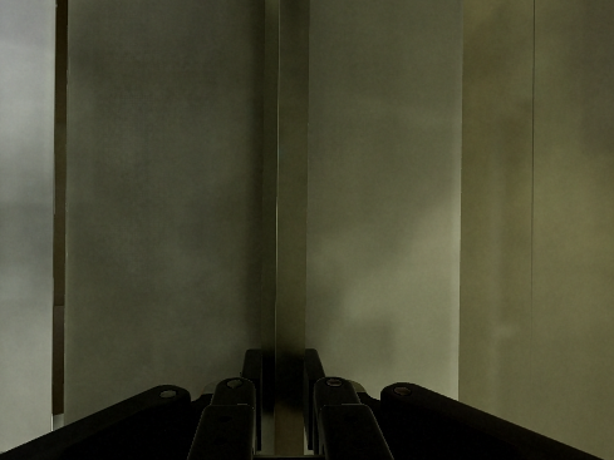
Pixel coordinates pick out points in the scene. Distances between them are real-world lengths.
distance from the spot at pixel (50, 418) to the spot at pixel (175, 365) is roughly 30.8 centimeters
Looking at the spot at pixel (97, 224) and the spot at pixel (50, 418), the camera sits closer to the spot at pixel (97, 224).
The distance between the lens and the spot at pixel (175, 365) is 14.8 centimeters.
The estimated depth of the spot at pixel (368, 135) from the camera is 20.2 centimeters.
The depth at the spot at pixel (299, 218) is 14.3 centimeters.
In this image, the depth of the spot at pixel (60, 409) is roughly 38.4 centimeters.
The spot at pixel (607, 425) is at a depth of 55.2 centimeters.
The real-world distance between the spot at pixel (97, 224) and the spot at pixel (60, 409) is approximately 36.5 centimeters.
